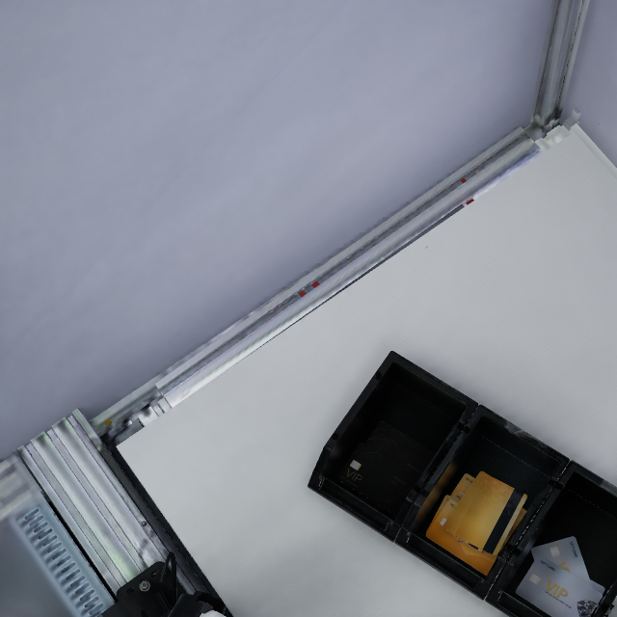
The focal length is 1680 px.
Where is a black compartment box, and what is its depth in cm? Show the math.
Pixel: (486, 444)
Edge pixels: (436, 570), (523, 430)
Size in pixels = sqrt((523 - 436)^2 + (570 - 430)^2) = 165 px
Real size ≈ 18.7 cm
Depth = focal length * real size / size in pixels = 1680 * 18.7 / 165 = 190.4 cm
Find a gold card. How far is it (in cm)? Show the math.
Pixel: (488, 531)
Edge pixels: (475, 546), (507, 485)
Size in pixels = sqrt((507 - 475)^2 + (546 - 485)^2) = 69 px
Real size ≈ 8.4 cm
Depth = focal length * real size / size in pixels = 1680 * 8.4 / 69 = 204.5 cm
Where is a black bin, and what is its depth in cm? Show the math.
Pixel: (415, 402)
Edge pixels: (347, 512), (432, 375)
Size in pixels = sqrt((432 - 347)^2 + (512 - 375)^2) = 161 px
Real size ≈ 18.7 cm
Depth = focal length * real size / size in pixels = 1680 * 18.7 / 161 = 195.1 cm
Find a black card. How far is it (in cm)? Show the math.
Pixel: (378, 486)
Edge pixels: (366, 497), (390, 459)
Size in pixels = sqrt((390 - 366)^2 + (497 - 459)^2) = 45 px
Real size ≈ 5.4 cm
Depth = focal length * real size / size in pixels = 1680 * 5.4 / 45 = 201.6 cm
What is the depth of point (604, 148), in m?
2.17
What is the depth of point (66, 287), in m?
1.76
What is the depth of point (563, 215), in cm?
209.4
